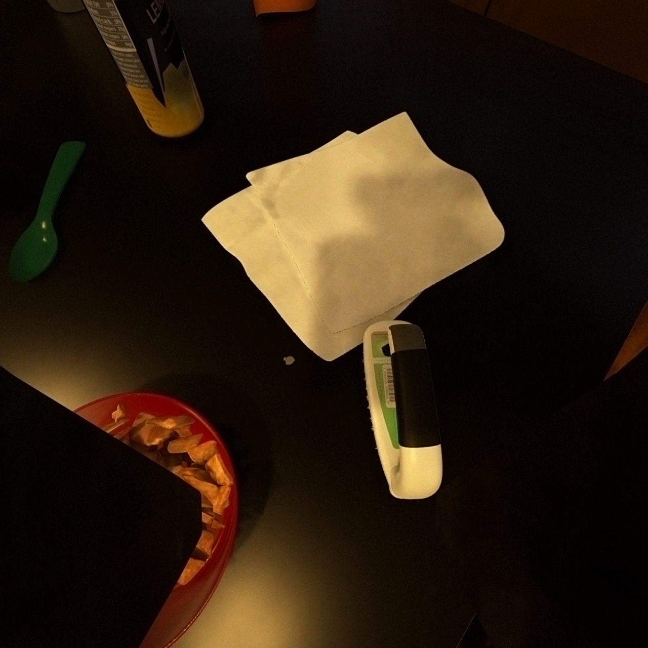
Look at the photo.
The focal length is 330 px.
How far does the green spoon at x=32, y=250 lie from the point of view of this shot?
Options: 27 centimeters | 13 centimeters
27 centimeters

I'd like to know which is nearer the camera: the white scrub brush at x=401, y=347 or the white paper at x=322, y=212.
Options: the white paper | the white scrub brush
the white scrub brush

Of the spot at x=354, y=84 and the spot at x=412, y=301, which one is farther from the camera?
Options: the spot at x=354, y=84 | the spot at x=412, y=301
the spot at x=354, y=84

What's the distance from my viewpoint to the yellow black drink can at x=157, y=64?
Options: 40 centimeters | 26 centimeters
26 centimeters

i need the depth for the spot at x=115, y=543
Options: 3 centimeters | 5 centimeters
5 centimeters

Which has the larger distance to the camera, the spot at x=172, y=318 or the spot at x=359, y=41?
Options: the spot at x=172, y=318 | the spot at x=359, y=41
the spot at x=359, y=41

